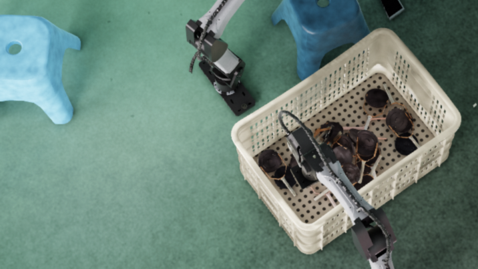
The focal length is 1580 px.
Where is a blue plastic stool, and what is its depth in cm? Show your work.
Pixel: (41, 82)
Edges: (37, 105), (40, 16)
Apparent size = √((40 − 37)² + (105 − 16)²) = 89 px
True size ≈ 24.8 cm
Distance = focal length × true size / apparent size = 1580 × 24.8 / 89 = 440.3 cm
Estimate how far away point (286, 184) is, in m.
4.371
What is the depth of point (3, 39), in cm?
432.3
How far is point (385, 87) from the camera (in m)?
4.479
